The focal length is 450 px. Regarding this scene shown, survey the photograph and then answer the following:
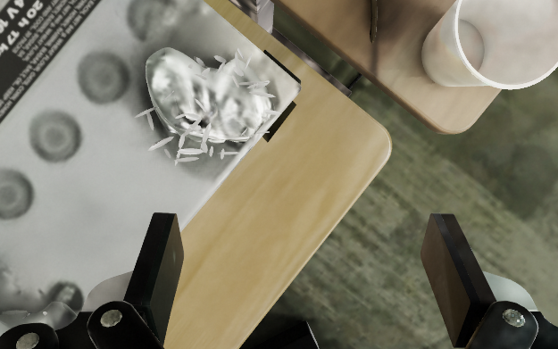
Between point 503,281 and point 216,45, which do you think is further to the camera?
point 216,45

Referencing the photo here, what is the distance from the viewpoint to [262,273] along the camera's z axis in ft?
1.424

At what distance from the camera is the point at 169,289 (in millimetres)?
139

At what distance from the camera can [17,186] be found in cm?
21.6

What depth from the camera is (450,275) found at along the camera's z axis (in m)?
0.133

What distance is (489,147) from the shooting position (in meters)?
1.136

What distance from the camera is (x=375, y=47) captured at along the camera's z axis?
1.375ft

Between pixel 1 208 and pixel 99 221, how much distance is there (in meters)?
0.047

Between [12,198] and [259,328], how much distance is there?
3.344 ft

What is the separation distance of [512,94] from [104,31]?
1.141 metres

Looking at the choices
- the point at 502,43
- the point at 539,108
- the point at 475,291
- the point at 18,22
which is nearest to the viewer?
the point at 475,291

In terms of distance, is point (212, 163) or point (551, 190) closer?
point (212, 163)

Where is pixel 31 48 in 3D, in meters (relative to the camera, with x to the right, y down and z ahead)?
(-0.117, -0.060, 0.211)

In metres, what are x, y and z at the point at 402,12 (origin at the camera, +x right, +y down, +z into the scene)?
(0.115, -0.152, 0.417)

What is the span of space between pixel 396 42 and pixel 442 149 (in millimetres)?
777

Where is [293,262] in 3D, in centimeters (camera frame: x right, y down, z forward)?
(1.4, 8.6, 43.4)

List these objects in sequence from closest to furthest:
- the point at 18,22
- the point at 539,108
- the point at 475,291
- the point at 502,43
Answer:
1. the point at 475,291
2. the point at 18,22
3. the point at 502,43
4. the point at 539,108

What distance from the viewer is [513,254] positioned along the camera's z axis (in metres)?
1.161

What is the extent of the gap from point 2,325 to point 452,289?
199 millimetres

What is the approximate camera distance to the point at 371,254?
1.150 metres

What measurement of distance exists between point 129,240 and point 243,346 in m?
1.027

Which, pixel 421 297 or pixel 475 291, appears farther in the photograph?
pixel 421 297

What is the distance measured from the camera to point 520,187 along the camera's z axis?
114.7cm
